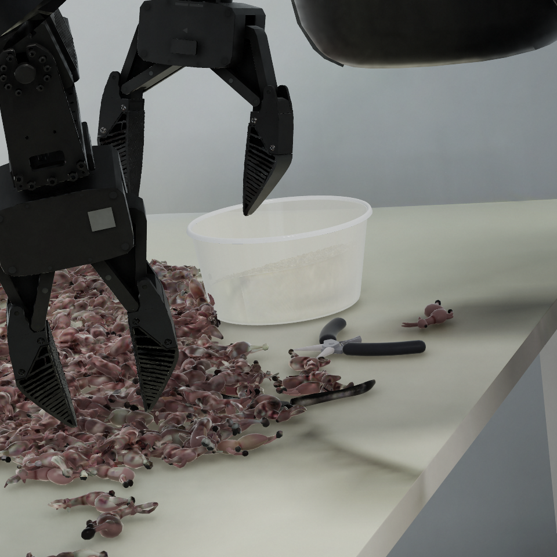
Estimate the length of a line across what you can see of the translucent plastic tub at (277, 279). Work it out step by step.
Physical size ≈ 12.7 cm
Edges: (200, 270), (364, 250)
Apparent size = √((364 − 200)² + (270 − 250)²) = 165 px
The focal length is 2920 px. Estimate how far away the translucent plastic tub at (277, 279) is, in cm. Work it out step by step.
Distance = focal length × physical size / apparent size = 2920 × 12.7 / 165 = 224.8 cm
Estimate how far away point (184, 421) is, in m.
1.995
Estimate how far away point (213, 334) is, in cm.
220.9
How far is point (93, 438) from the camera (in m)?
1.960
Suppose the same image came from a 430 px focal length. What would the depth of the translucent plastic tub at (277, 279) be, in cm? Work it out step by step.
Distance = focal length × physical size / apparent size = 430 × 12.7 / 165 = 33.1 cm
